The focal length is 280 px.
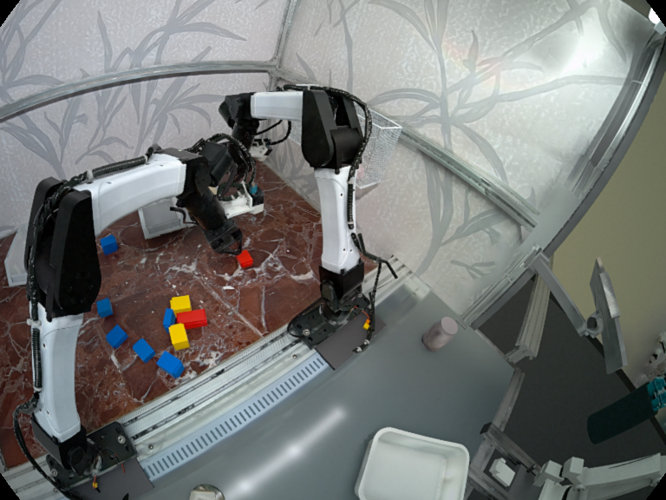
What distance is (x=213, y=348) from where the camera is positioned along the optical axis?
499 mm

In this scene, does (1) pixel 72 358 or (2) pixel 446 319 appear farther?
(2) pixel 446 319

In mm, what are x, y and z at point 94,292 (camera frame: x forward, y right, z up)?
(220, -260, -47)

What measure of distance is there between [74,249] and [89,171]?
0.085 meters

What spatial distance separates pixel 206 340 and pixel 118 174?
0.379 meters

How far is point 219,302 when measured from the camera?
1.893 feet

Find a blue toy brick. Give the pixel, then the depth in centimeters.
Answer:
[168,359], 42.2 centimeters

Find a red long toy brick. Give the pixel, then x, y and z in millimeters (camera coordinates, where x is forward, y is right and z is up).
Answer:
[194, 321], at (504, -283, -147)

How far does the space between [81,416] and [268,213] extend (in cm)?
74.3

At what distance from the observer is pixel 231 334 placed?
1.747 ft

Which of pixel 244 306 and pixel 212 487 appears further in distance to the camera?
pixel 244 306

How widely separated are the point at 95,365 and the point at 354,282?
1.864 feet

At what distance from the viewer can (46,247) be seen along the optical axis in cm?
17.7

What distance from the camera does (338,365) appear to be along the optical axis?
0.540 m

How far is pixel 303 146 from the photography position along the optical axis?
42.4cm

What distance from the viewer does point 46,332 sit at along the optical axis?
167mm

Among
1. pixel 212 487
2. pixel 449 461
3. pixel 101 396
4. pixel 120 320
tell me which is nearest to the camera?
pixel 212 487

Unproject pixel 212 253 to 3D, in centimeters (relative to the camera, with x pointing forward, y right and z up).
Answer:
(66.8, -31.0, -0.8)

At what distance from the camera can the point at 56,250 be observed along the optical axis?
0.165m
